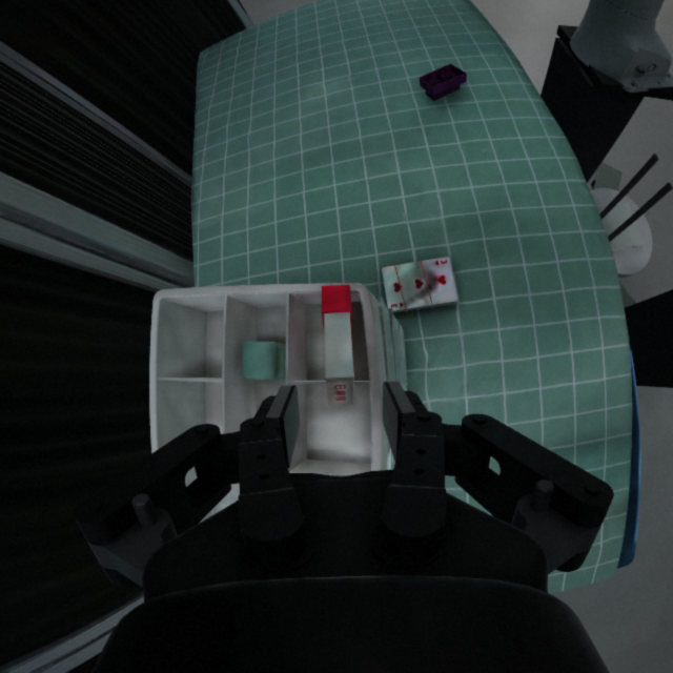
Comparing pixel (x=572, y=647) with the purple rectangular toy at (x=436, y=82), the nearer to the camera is pixel (x=572, y=647).
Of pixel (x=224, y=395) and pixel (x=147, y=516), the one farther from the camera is pixel (x=224, y=395).
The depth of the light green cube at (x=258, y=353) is 22.9 cm.
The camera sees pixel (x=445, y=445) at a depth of 10.6 cm.
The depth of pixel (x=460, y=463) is 10.6 cm.
